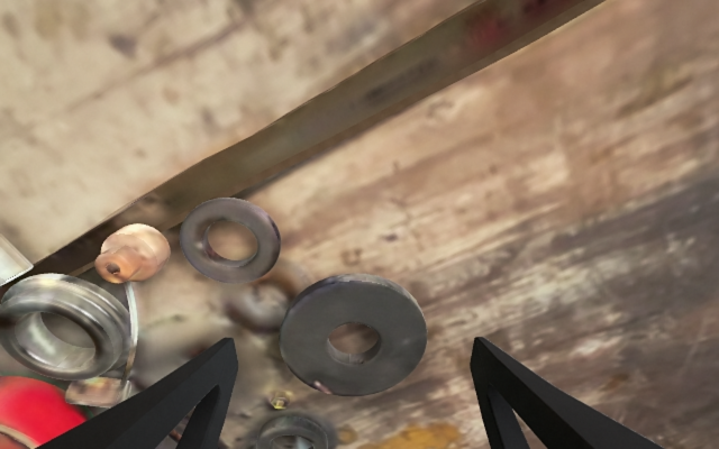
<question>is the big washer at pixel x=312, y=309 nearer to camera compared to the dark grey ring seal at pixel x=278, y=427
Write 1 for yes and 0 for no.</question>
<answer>1</answer>
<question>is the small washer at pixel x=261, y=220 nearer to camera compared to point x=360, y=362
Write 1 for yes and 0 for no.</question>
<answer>1</answer>
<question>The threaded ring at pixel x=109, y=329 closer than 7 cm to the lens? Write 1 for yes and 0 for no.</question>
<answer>0</answer>
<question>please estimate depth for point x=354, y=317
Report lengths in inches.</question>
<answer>I'd say 4.4 in.</answer>
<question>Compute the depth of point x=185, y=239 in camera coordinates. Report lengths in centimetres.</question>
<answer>Depth: 10.1 cm.</answer>
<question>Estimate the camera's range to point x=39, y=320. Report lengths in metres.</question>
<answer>The depth is 0.118 m.</answer>
